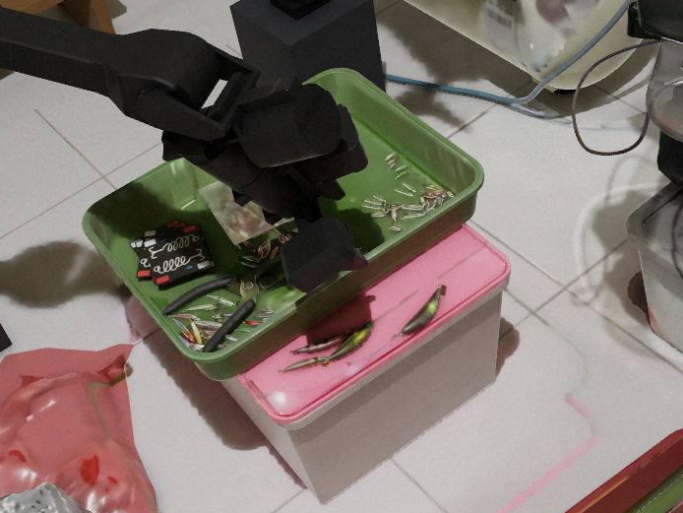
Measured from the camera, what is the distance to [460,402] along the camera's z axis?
46.64 inches

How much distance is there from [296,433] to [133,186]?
0.33 m

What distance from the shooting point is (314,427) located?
3.339 ft

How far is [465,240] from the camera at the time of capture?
3.615ft

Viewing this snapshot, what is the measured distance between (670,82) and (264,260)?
46.5cm

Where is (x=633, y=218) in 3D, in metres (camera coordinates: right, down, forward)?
(0.303, -0.040, 1.121)

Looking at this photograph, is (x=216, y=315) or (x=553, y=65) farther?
(x=553, y=65)

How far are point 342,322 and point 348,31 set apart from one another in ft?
1.72

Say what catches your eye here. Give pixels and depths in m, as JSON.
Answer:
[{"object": "pink lidded box", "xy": [361, 435], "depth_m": 1.088}, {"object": "black card", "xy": [165, 254], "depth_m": 1.122}]

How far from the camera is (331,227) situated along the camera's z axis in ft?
2.98

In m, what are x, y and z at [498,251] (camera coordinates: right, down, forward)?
(0.157, -0.005, 1.082)

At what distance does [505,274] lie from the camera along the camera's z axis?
1.06 m

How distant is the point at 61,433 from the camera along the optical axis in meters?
1.19

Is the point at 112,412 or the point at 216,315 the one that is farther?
the point at 112,412

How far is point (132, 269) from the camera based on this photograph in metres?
1.13

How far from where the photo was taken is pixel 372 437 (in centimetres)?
110.6

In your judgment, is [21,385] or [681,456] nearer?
[681,456]

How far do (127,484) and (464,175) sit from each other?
48.3cm
